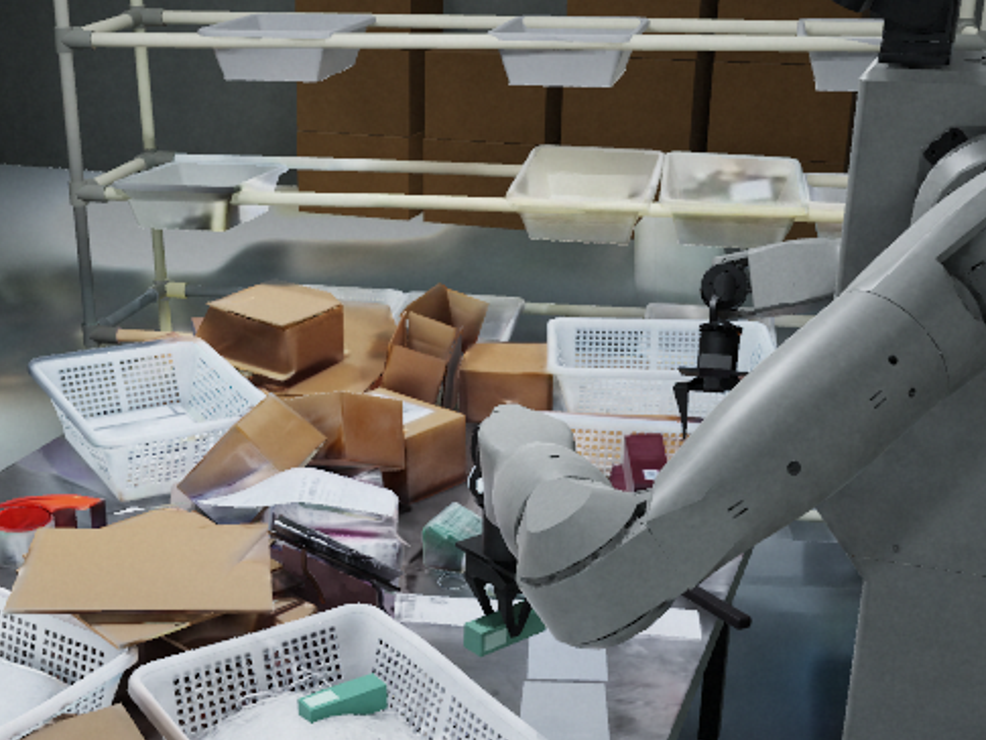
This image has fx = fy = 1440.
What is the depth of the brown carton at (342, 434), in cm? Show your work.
Real size ~ 10.7 cm
Endpoints: (340, 465), (347, 392)
Apparent size = sqrt((347 - 340)**2 + (465 - 392)**2) = 73 px
Distance from the camera = focal length * real size / apparent size = 1440 * 10.7 / 73 = 211.1 cm
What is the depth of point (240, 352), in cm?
261.1
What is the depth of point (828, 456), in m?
1.06
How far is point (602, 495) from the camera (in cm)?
108.4
